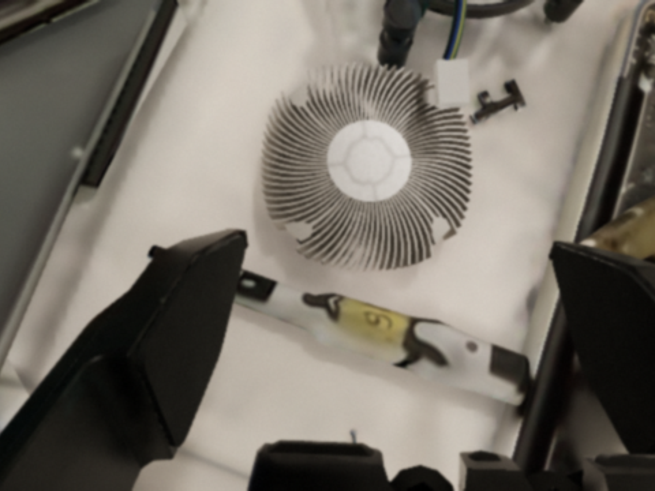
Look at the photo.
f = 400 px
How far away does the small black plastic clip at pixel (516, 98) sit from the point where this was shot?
17.6 centimeters
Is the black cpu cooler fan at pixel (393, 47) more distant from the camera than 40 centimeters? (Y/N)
N
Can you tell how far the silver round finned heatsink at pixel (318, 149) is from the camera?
15.9 centimeters
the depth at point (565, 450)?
14.6 centimeters
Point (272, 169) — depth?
15.9 centimeters
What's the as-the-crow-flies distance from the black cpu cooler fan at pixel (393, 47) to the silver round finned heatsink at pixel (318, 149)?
5.2 centimeters
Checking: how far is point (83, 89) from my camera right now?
14.4 centimeters
